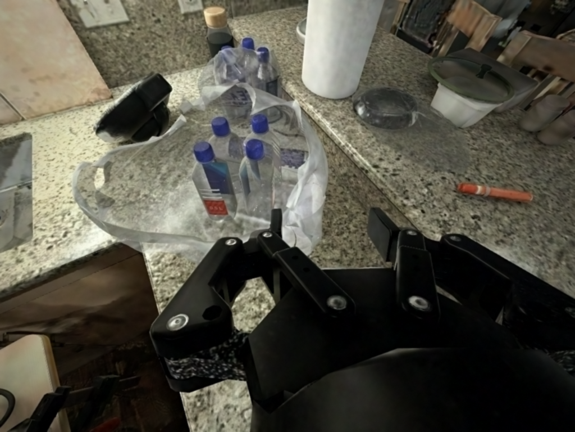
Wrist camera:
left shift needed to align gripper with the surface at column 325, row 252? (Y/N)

N

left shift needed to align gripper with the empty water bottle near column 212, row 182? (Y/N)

Y

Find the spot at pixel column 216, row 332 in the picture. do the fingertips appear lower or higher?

higher

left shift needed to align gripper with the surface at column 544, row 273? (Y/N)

N

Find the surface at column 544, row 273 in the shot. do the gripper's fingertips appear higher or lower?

higher

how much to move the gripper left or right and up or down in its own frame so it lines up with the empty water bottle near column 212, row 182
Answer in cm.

left: 15 cm; down: 4 cm

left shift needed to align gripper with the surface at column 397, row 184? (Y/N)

N

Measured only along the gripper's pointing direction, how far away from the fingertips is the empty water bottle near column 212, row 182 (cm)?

22 cm

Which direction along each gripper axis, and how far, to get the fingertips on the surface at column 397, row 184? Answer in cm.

right: 19 cm; down: 5 cm; forward: 25 cm

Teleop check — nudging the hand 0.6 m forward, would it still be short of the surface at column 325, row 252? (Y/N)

N

